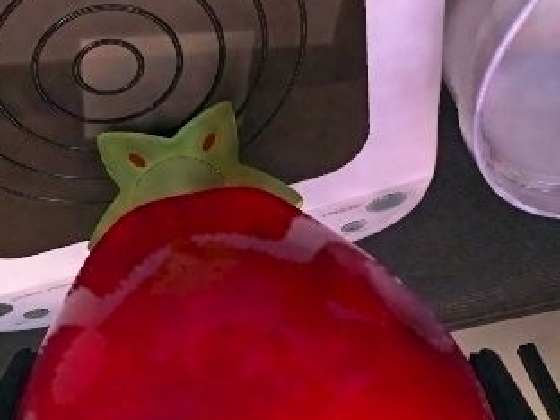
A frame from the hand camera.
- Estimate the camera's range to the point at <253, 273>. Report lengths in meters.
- About 0.083 m
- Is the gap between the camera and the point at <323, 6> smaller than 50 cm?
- Yes
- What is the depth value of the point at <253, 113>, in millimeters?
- About 210 mm
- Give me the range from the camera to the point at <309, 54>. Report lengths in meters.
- About 0.200 m
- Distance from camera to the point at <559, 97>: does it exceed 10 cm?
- Yes
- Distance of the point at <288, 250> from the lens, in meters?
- About 0.087 m
